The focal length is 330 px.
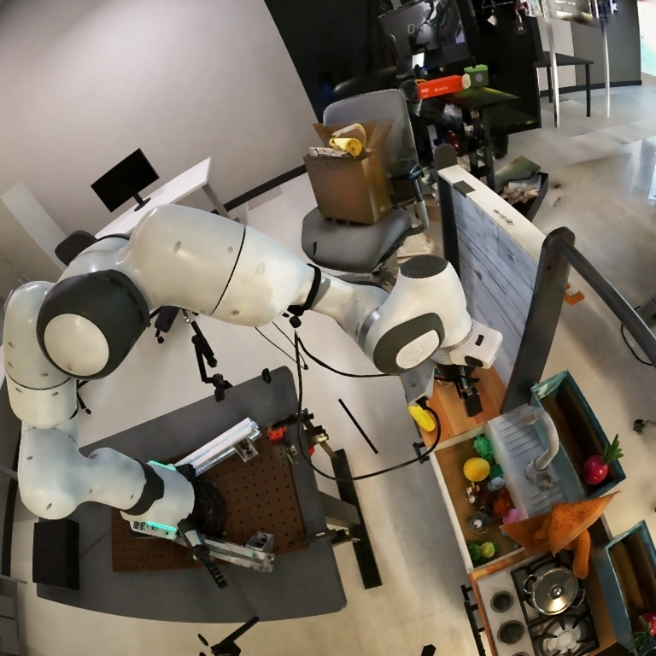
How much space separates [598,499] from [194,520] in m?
0.80

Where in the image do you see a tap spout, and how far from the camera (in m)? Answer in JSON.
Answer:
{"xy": [528, 414], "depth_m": 0.540}

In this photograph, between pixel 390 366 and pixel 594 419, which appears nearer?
pixel 390 366

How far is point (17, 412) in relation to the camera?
11.55 inches

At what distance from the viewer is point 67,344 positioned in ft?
0.74

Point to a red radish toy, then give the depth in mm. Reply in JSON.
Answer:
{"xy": [595, 470], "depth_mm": 421}

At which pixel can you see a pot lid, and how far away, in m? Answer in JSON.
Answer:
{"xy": [560, 591], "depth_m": 0.367}

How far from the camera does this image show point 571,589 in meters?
0.36

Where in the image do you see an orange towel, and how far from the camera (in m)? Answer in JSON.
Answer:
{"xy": [563, 526], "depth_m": 0.400}

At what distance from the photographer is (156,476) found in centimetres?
56.6

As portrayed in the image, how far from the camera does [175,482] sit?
2.009 ft

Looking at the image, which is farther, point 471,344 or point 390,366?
point 471,344

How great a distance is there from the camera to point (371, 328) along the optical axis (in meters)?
0.45

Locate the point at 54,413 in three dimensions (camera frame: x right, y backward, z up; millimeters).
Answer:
(-363, -322, -114)

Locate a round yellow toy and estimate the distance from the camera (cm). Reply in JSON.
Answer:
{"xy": [477, 470], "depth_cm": 69.0}

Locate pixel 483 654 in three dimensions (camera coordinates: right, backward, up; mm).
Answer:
(343, -414, -723)

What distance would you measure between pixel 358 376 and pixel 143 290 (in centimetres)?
37.4

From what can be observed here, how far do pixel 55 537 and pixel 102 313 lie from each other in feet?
3.51

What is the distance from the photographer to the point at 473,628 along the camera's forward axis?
466 mm

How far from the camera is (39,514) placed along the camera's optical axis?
0.30 m

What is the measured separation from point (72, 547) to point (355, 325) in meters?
1.11

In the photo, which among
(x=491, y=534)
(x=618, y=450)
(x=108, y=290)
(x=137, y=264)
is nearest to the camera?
(x=108, y=290)
